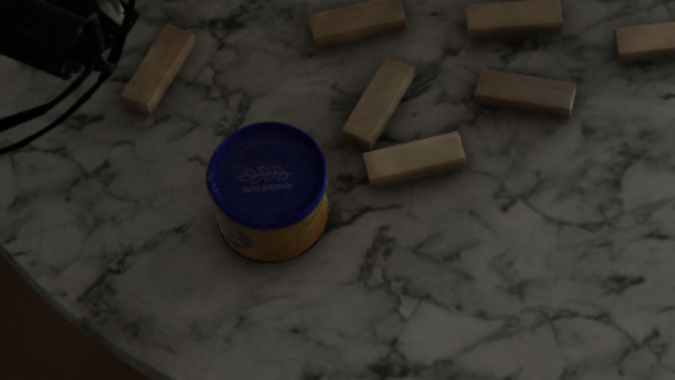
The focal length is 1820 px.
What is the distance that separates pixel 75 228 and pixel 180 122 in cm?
12.0

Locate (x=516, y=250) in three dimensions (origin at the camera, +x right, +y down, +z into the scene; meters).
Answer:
(0.133, 0.045, 1.353)

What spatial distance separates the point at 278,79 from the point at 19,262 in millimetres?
247

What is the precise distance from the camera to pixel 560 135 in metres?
1.400

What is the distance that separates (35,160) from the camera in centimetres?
142.9

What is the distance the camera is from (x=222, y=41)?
4.825 ft

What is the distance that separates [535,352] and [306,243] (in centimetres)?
19.0

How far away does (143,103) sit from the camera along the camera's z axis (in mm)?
1428

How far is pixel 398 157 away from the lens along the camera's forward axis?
1384 millimetres

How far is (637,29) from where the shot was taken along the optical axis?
142.4 cm

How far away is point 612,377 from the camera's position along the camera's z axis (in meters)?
1.295

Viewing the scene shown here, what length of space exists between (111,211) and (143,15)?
183mm

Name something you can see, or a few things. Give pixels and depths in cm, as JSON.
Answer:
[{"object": "wooden block", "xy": [154, 69], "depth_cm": 144.4}, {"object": "container", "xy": [273, 168], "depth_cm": 132.8}]

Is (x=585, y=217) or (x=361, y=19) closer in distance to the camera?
(x=585, y=217)

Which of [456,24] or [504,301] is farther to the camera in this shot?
[456,24]

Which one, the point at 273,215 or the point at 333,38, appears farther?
the point at 333,38

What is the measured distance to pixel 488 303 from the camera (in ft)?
4.374

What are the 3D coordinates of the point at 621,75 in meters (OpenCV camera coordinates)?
(0.224, -0.090, 1.422)
